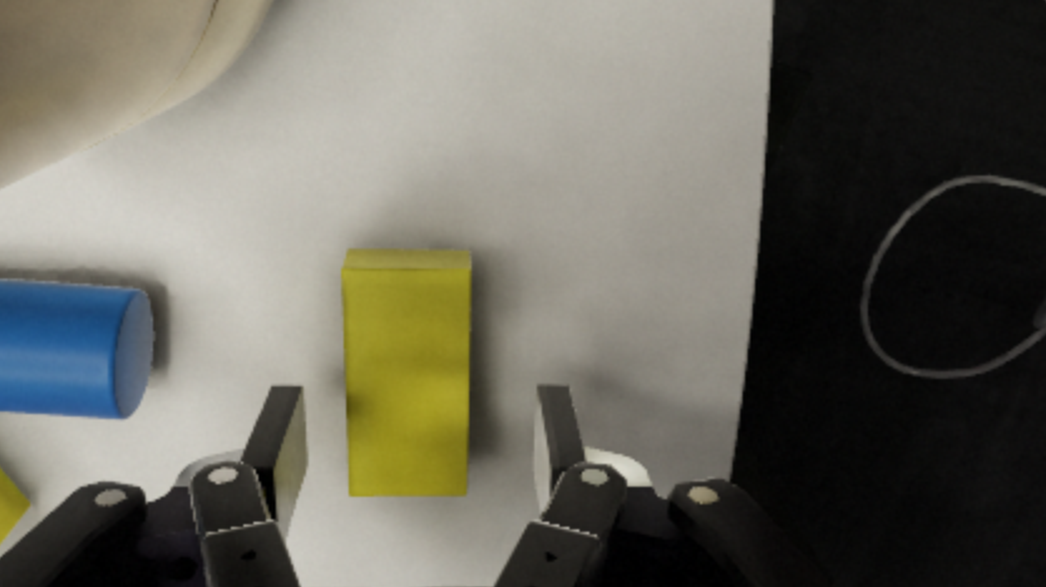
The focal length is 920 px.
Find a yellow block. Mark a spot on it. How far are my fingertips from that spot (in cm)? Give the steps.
Where the fingertips would meet: at (420, 417), depth: about 21.5 cm
Yellow block: at (405, 417), depth: about 22.1 cm
Ahead = object depth - fingertip depth = 22.1 - 21.5 = 0.6 cm
Right of the fingertips: about -0.4 cm
Down from the fingertips: about 0.1 cm
Total distance = sqrt(ahead^2 + right^2 + down^2) = sqrt(0.6^2 + (-0.4)^2 + 0.1^2) = 0.7 cm
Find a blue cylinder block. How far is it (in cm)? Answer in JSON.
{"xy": [33, 359], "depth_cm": 19.9}
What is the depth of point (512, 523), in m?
0.247
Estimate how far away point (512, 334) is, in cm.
23.0
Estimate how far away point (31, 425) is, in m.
0.237
